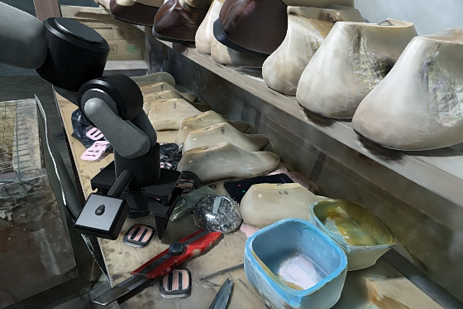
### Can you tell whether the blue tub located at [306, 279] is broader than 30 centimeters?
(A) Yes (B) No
(B) No

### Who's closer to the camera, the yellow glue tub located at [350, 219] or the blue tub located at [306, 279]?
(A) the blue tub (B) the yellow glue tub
(A) the blue tub

